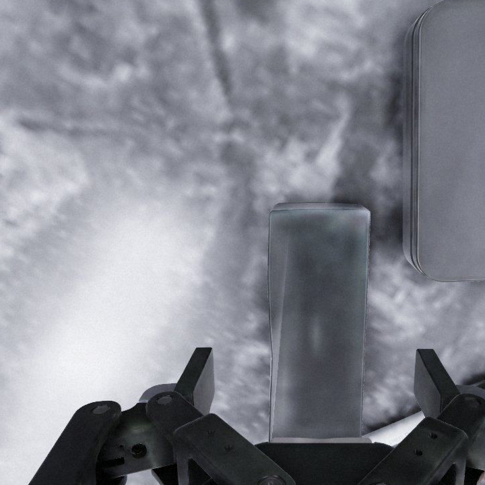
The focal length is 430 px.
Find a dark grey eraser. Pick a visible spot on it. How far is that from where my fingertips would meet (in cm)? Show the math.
Where the fingertips would meet: at (313, 356), depth ~ 20.0 cm
Dark grey eraser: at (304, 287), depth ~ 20.4 cm
Forward = object depth - fingertip depth = 20.4 - 20.0 = 0.4 cm
Right of the fingertips ~ -0.4 cm
Down from the fingertips ~ -3.1 cm
Total distance = sqrt(forward**2 + right**2 + down**2) = sqrt(0.4**2 + (-0.4)**2 + (-3.1)**2) = 3.2 cm
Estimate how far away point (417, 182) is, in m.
0.198
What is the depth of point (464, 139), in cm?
19.4
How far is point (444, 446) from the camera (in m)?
0.112
